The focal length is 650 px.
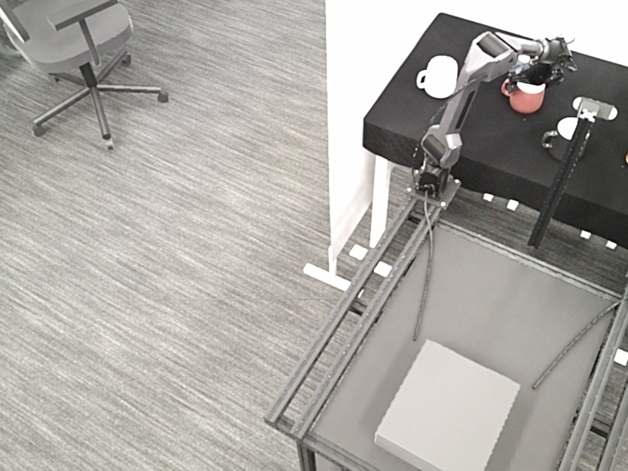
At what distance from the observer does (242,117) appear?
3.059 m

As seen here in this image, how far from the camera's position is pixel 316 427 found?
1480mm

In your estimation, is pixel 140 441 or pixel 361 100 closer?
pixel 361 100

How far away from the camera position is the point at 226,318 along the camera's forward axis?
7.989ft

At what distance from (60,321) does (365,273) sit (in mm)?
1348

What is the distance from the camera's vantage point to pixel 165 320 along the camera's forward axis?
7.999 feet

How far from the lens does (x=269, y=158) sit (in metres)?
2.901

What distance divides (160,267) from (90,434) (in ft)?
2.241

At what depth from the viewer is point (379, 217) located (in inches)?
95.59

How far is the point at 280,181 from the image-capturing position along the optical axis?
2.820m

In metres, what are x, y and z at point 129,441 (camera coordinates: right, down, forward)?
(-0.617, 0.687, 2.174)

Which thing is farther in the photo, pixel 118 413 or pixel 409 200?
pixel 118 413

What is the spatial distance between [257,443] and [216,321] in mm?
492

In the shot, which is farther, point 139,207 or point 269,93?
point 269,93

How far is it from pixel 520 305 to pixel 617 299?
251 mm

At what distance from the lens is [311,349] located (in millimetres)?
1569

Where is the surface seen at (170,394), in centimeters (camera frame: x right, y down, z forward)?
(-50.0, 55.2, 226.7)

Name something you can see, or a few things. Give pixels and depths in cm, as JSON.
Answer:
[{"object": "white cup", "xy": [444, 72], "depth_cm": 203.5}]
